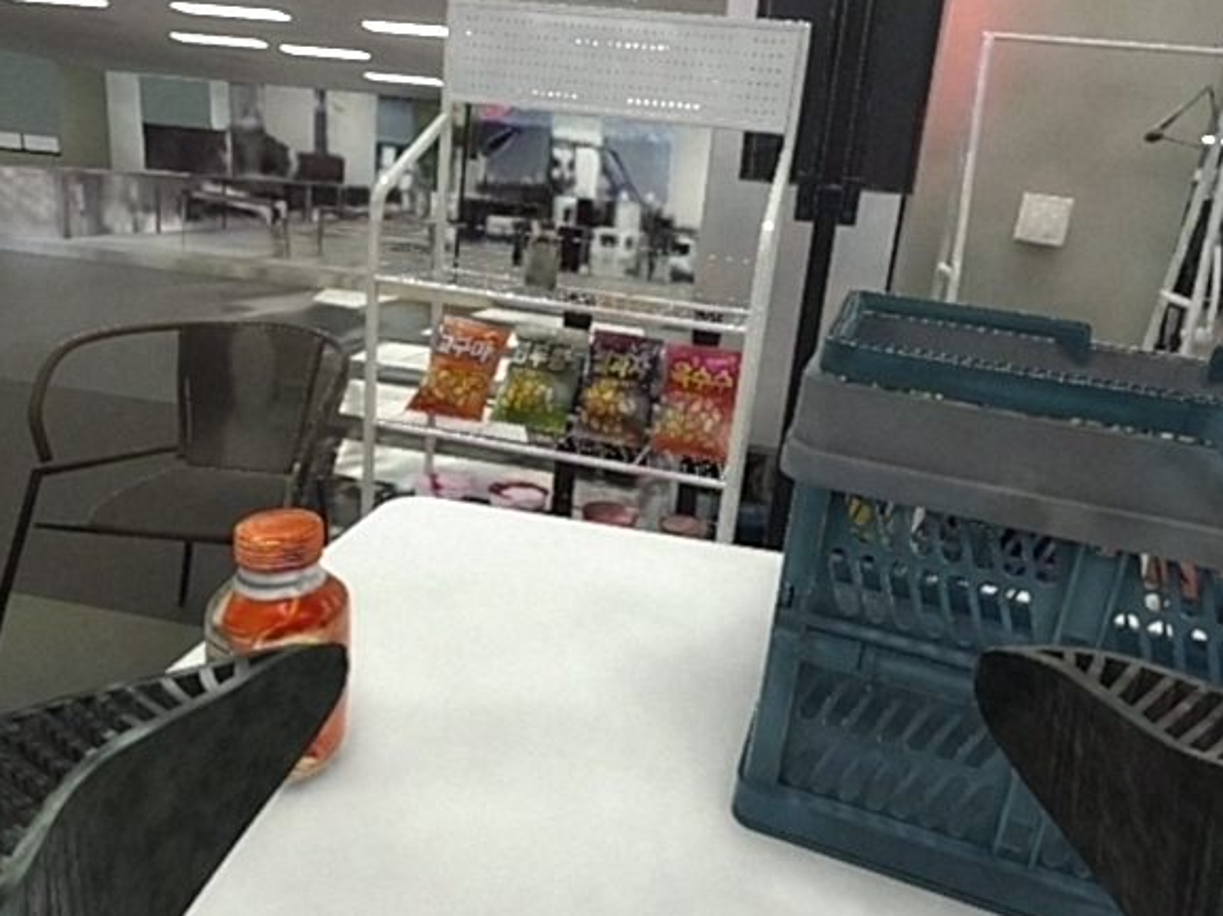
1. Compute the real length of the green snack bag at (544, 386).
0.2 meters
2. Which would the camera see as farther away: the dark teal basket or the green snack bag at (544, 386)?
the green snack bag
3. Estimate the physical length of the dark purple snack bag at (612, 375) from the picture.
0.2 meters
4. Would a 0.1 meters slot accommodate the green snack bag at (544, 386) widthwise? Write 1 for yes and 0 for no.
0
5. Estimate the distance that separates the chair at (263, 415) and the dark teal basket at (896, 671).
1.9 meters
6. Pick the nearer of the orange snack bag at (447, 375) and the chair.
the orange snack bag
